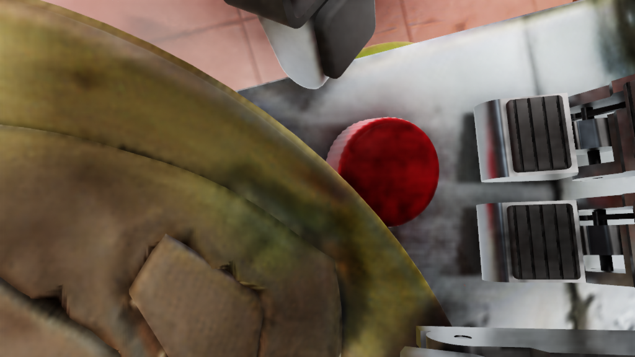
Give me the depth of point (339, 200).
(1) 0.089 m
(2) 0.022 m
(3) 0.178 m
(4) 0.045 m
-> (1)
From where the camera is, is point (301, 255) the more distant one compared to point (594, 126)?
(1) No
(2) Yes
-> (1)
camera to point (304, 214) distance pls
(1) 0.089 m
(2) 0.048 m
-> (1)
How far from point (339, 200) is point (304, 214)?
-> 0.009 m.
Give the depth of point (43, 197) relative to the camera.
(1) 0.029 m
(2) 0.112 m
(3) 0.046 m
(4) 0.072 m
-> (4)
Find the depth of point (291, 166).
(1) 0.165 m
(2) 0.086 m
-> (2)
